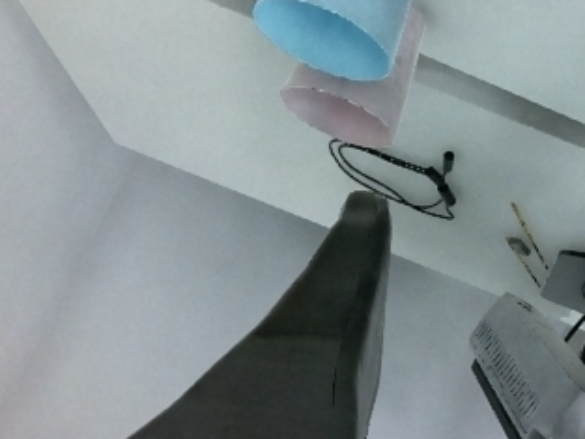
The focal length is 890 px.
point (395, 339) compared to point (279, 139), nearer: point (279, 139)
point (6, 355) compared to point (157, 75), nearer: point (157, 75)
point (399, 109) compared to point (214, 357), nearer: point (399, 109)
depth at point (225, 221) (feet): 4.6
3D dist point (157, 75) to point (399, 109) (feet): 1.4
